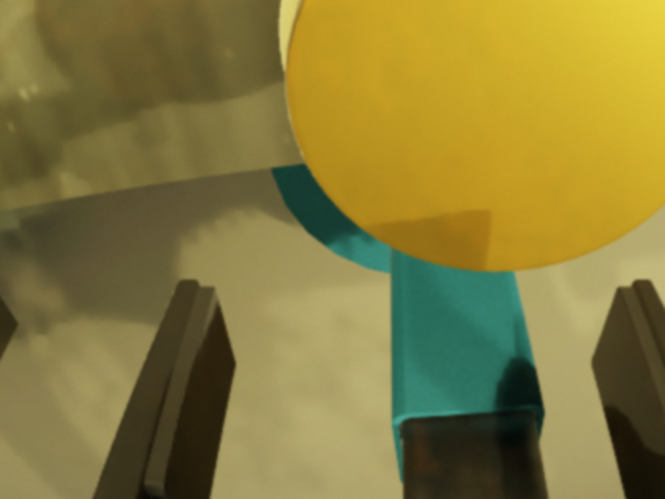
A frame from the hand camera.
Question: What distance separates the point at (366, 158) from the camera in cm? Round it. Answer in a sentence.
Answer: The distance from the camera to the point at (366, 158) comes out to 12 centimeters.

Question: What distance separates the point at (537, 70) from the camera in cm? Round it. Answer in a sentence.
Answer: The distance from the camera to the point at (537, 70) comes out to 11 centimeters.

Question: What distance separates the point at (483, 376) from the camera in cm? Round it. Answer in a sentence.
Answer: The distance from the camera to the point at (483, 376) comes out to 55 centimeters.

Question: What distance separates the point at (514, 470) from the camera in cm? Round it. Answer in a sentence.
Answer: The distance from the camera to the point at (514, 470) comes out to 48 centimeters.

Question: What distance separates the point at (595, 30) from the camera in cm? Round it. Answer in a sentence.
Answer: The distance from the camera to the point at (595, 30) comes out to 10 centimeters.

